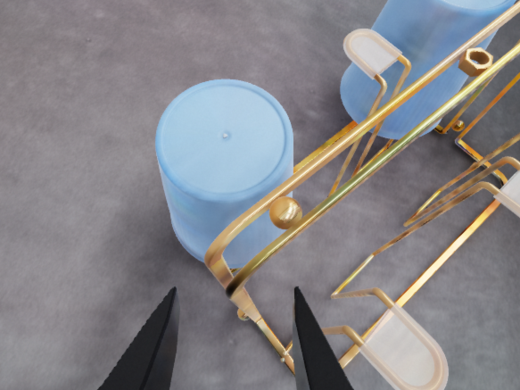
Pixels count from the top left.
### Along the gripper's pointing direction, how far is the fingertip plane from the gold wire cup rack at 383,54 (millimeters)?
~88 millimeters

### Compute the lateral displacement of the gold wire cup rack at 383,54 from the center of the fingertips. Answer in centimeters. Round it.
right: 7 centimeters

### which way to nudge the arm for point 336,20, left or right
right

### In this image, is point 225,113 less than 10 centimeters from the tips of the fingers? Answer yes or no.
yes

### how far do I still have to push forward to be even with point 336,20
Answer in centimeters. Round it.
~32 centimeters

